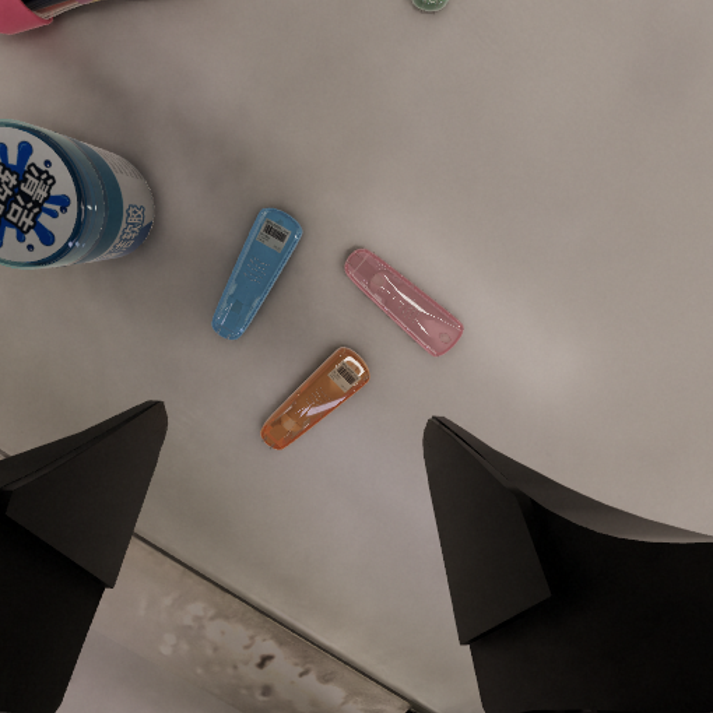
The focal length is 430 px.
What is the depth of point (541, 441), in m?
0.300
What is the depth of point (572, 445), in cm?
30.0
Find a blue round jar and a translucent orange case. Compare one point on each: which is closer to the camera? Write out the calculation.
Blue round jar: at (122, 178), depth: about 22.8 cm
Translucent orange case: at (337, 383), depth: about 27.6 cm
Compare the depths: 22.8 < 27.6
Closer to the camera: blue round jar
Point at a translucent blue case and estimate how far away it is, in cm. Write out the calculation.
Location: (274, 249)
Opposite edges: (227, 329), (286, 212)
Size in the image = sqrt((286 - 227)^2 + (329 - 212)^2) = 131 px
Real size: about 8.2 cm
Depth = focal length * real size / size in the image = 430 * 8.2 / 131 = 26.9 cm
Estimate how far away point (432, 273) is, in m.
0.273
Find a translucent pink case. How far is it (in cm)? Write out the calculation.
Location: (408, 298)
Opposite edges: (359, 266), (454, 345)
Size in the image = sqrt((454 - 359)^2 + (345 - 266)^2) = 124 px
Real size: about 7.8 cm
Depth = focal length * real size / size in the image = 430 * 7.8 / 124 = 27.0 cm
